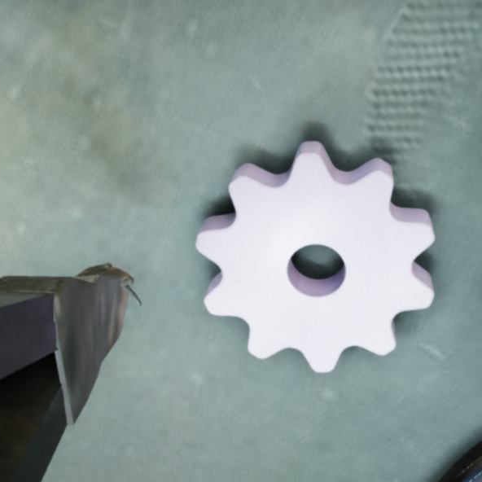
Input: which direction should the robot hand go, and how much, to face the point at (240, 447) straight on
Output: left 0.022 meters, then down 0.063 meters
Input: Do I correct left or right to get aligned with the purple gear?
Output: left
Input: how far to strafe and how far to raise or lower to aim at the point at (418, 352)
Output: right 0.025 meters, then down 0.032 meters
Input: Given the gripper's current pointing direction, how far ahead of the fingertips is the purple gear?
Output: about 0.016 meters
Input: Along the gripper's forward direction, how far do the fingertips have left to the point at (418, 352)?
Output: about 0.024 meters
